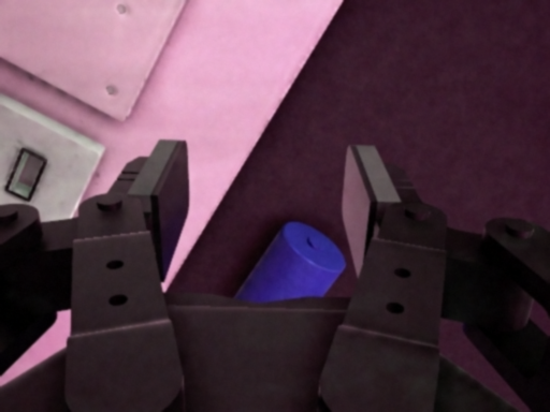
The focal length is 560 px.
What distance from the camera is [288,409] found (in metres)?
0.067

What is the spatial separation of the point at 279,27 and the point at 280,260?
9.3cm

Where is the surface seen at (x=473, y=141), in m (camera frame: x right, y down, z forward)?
(0.084, -0.028, 0.239)

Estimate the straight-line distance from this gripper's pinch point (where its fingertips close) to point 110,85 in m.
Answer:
0.095

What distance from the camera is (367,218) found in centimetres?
12.0

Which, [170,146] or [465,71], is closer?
[170,146]

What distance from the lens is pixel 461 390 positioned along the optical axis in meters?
0.071

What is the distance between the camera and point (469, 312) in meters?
0.110

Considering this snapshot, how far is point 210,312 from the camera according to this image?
0.273 ft

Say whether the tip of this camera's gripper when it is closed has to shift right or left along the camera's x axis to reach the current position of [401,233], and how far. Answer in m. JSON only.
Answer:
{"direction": "right", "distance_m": 0.026}

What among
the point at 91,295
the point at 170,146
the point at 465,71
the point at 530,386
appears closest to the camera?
the point at 91,295

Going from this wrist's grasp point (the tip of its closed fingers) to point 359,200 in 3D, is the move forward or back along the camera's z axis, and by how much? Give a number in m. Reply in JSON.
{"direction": "back", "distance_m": 0.020}

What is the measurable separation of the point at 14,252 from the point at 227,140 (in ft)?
0.456

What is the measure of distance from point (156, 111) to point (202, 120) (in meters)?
0.019

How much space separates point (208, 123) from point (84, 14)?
61 millimetres

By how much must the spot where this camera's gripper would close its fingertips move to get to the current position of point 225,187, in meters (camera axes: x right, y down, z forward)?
(-0.019, -0.002, 0.090)

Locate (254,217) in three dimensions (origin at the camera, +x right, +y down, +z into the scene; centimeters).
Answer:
(-1.0, 0.5, 25.6)

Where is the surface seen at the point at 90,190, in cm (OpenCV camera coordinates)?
(-8.0, -0.7, 24.3)

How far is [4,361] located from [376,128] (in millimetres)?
173

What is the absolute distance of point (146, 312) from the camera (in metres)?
0.073

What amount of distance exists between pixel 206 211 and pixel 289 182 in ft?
0.127

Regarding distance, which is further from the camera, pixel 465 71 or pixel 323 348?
pixel 465 71

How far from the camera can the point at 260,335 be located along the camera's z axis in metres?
0.079

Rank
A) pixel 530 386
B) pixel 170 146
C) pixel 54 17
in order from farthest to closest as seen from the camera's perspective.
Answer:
pixel 54 17
pixel 170 146
pixel 530 386

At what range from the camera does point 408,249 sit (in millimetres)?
90

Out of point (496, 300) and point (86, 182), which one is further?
point (86, 182)

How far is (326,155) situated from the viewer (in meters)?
0.242
